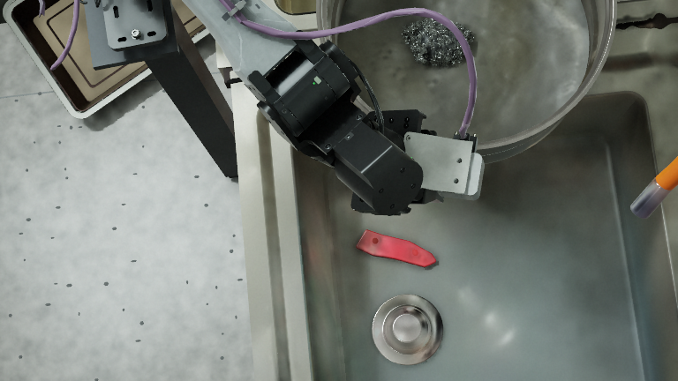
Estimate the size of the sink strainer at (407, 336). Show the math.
Real span ≈ 8.6 cm
Edge pixels: (407, 293), (407, 364)
Span in the image = 364 - 293 = 71 px
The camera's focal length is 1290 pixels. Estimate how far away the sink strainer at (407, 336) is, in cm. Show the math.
Depth = focal length * real span / span in the image = 1290 * 8.6 / 71 = 156.3 cm
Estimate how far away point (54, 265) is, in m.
2.427
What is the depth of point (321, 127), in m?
1.152
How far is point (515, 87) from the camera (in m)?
1.470
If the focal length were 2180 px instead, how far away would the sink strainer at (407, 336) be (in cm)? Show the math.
Depth = focal length * real span / span in the image = 2180 * 8.6 / 71 = 264.1 cm
